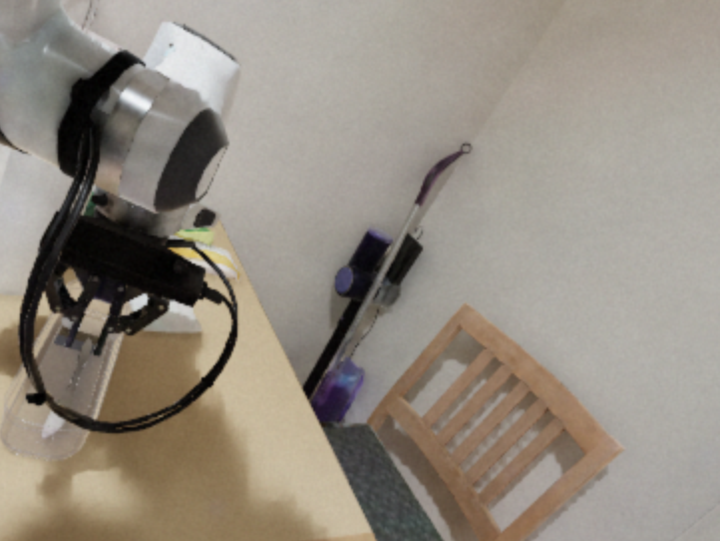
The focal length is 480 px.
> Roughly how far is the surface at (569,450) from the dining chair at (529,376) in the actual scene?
approximately 17.6 cm
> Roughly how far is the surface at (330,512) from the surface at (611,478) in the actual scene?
approximately 73.2 cm
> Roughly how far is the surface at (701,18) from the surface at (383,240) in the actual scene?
approximately 86.7 cm
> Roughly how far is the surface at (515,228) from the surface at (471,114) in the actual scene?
approximately 37.4 cm
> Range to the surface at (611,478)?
approximately 103.4 cm
